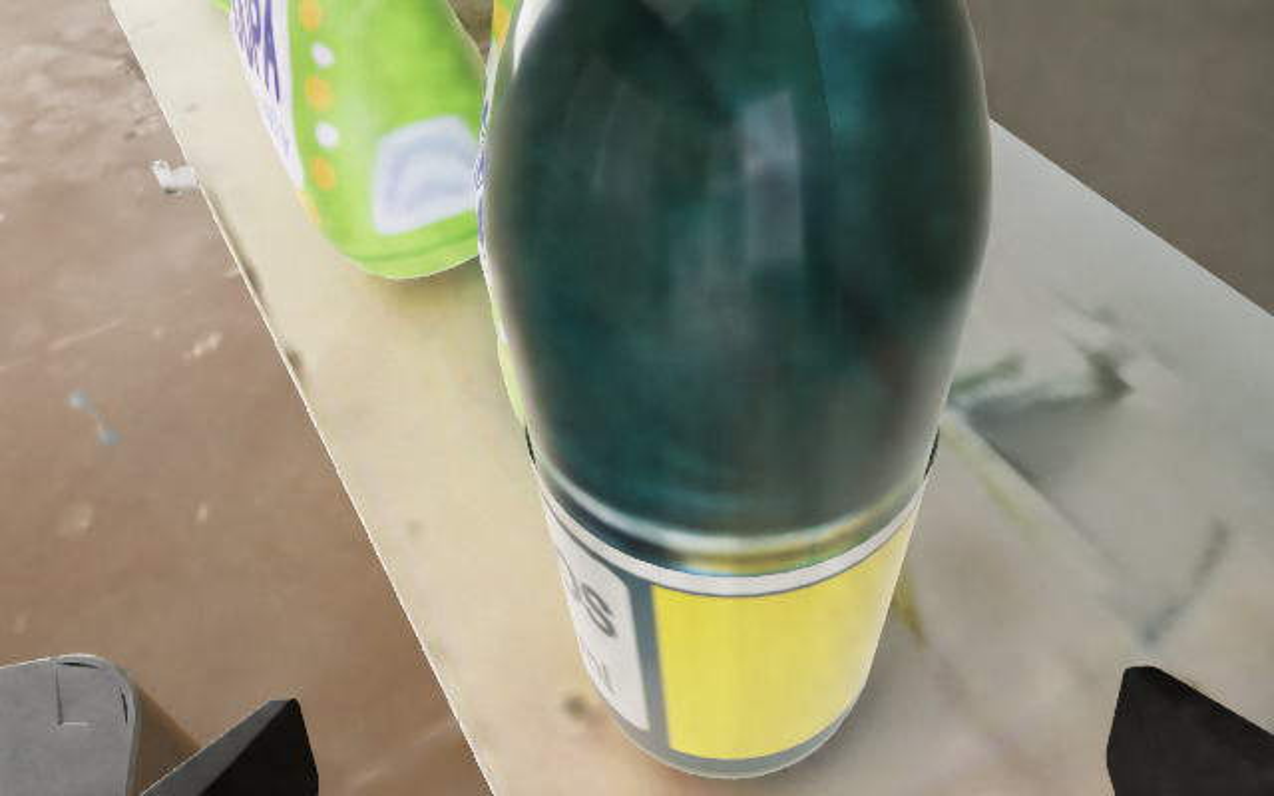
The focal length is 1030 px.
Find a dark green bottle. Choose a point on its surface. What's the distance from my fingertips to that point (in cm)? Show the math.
Where the fingertips would meet: at (701, 727), depth ≈ 11.4 cm
Dark green bottle: at (705, 170), depth ≈ 11.6 cm
Ahead = object depth − fingertip depth = 11.6 − 11.4 = 0.2 cm
Right of the fingertips ≈ 0.1 cm
Down from the fingertips ≈ -6.2 cm
Total distance = √(ahead² + right² + down²) = √(0.2² + 0.1² + (-6.2)²) = 6.2 cm
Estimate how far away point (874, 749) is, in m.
0.259
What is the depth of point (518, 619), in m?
0.288
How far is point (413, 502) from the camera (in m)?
0.315
